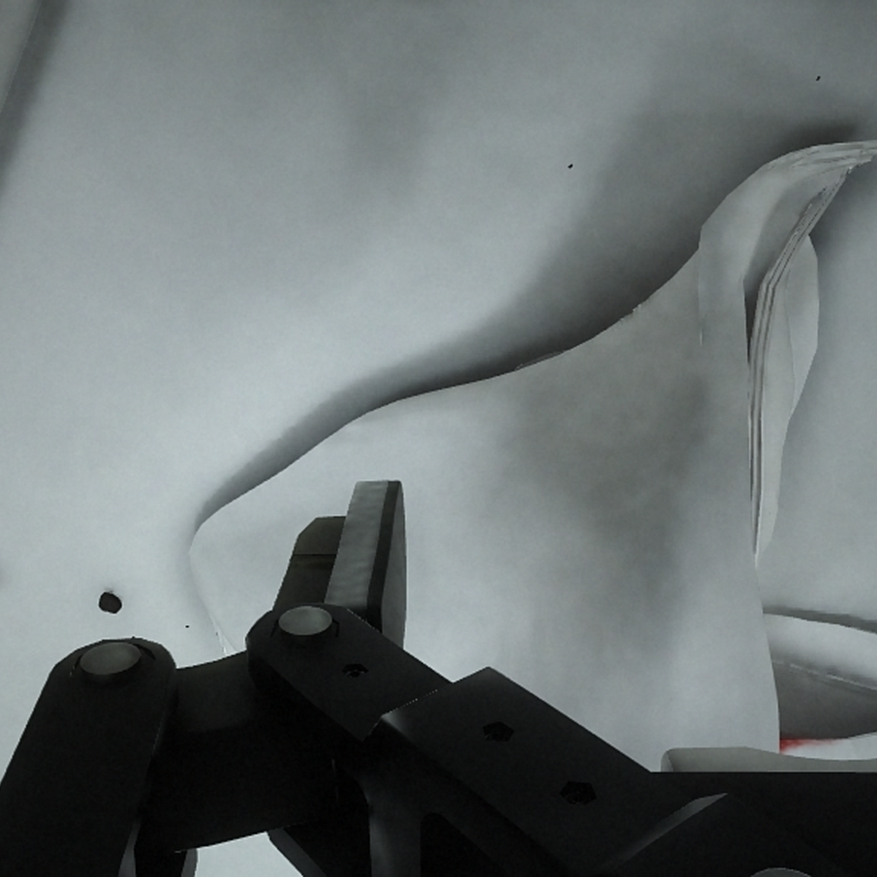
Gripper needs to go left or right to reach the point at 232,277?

left

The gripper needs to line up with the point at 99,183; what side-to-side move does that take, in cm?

left: 10.7 centimeters

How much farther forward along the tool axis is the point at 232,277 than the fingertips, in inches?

2.6 inches

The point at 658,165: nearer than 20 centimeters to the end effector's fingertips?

yes

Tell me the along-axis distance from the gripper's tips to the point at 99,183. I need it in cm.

6.6 centimeters

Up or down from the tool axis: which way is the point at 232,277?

up

